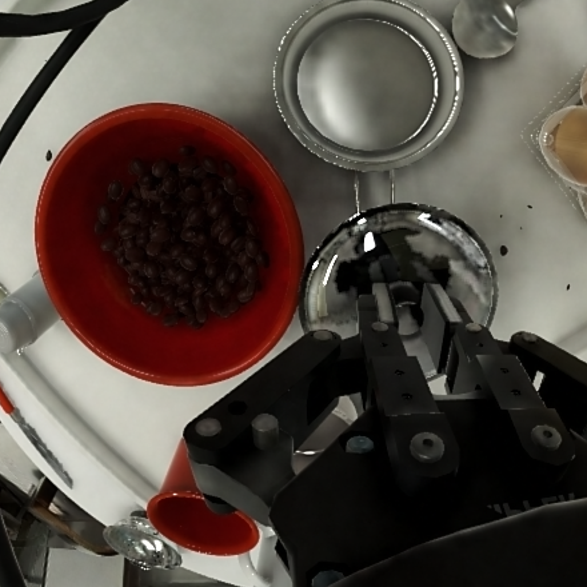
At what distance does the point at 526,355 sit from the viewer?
10.7 cm

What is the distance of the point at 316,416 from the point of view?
0.377 ft

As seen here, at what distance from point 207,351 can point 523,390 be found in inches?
7.73

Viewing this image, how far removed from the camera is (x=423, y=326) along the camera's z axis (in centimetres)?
16.0

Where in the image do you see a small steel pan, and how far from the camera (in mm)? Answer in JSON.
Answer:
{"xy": [399, 88], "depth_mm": 203}

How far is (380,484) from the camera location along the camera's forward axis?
0.225 feet

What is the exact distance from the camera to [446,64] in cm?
18.1

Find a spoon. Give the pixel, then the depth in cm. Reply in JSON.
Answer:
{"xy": [491, 24], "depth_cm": 17.7}

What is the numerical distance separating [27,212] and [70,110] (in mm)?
87

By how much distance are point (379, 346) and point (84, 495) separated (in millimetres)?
477

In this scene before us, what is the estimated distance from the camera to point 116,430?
13.30 inches

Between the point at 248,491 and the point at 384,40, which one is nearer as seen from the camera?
the point at 248,491

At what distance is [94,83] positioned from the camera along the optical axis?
215mm

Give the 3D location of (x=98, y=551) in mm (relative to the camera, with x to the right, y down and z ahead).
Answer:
(-510, 641, 770)

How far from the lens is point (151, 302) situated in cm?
25.4

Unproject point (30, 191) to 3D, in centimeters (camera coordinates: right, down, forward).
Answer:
(-20.0, -7.8, 24.8)

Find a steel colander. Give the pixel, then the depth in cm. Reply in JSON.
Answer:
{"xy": [143, 535], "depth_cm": 41.3}

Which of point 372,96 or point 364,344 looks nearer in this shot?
point 364,344

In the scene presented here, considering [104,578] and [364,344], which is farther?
[104,578]

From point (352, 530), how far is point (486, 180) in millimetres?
226
